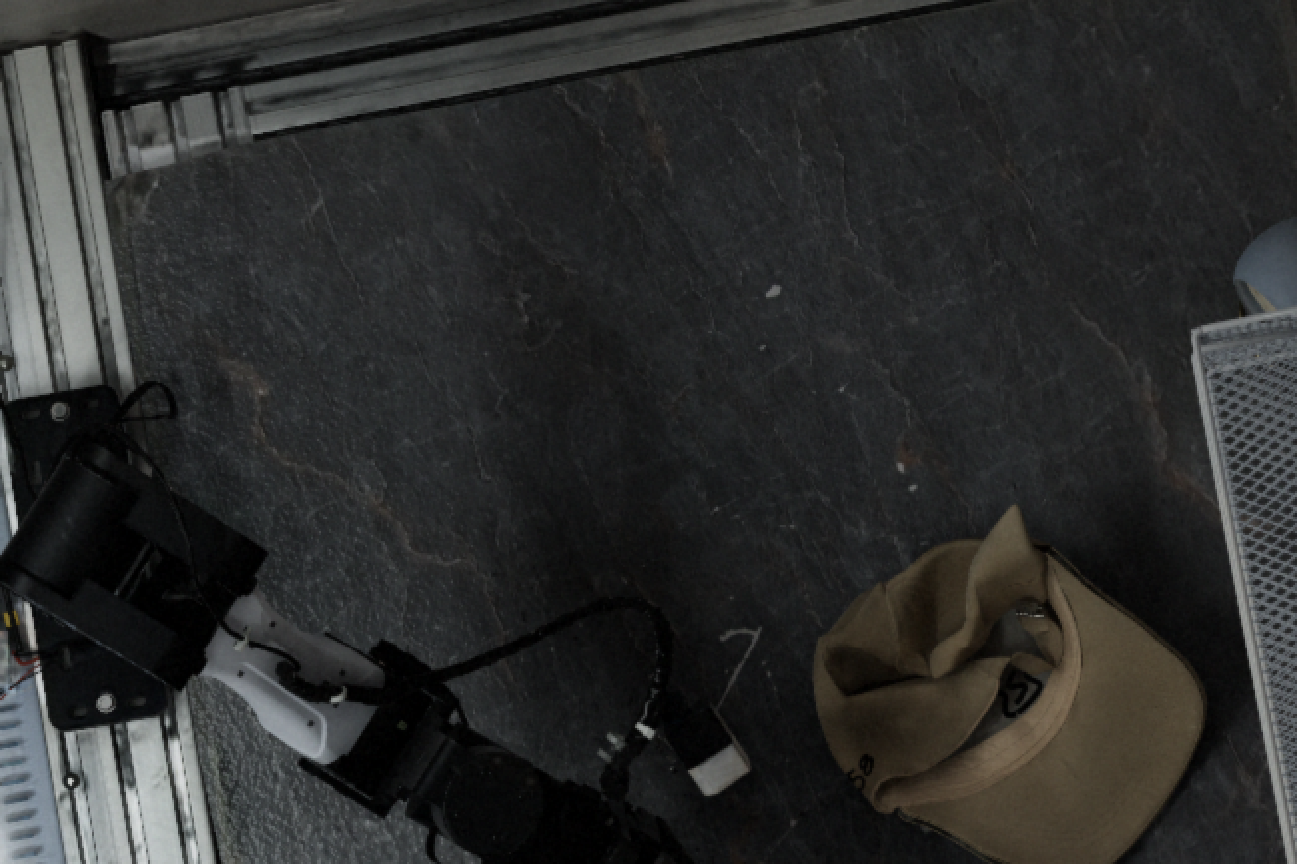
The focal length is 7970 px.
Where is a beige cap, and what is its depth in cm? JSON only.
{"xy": [966, 759], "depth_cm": 471.8}
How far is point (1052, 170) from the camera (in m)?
4.782
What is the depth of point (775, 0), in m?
4.817
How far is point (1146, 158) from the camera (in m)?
4.781
